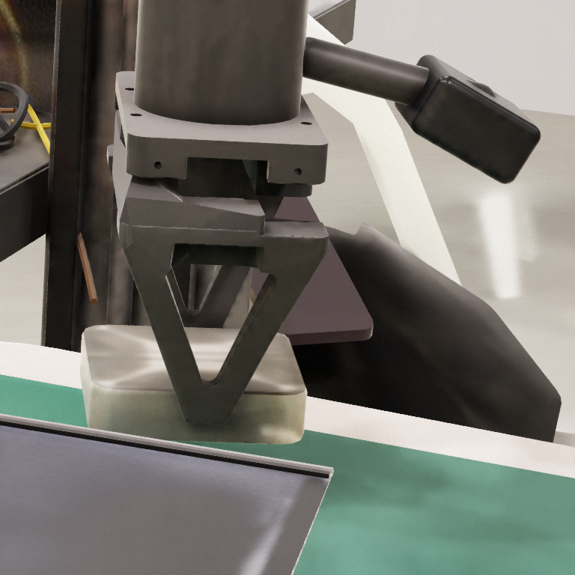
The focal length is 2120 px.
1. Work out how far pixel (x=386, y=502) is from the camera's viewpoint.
0.76 metres.
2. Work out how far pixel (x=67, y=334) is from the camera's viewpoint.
1.22 metres.
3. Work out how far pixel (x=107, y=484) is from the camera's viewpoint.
0.39 metres.
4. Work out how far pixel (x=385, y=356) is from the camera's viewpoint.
1.55 metres.
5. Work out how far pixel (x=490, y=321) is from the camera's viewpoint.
1.68 metres.
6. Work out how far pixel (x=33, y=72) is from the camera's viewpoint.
1.36 metres.
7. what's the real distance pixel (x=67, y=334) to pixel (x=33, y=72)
0.22 metres.
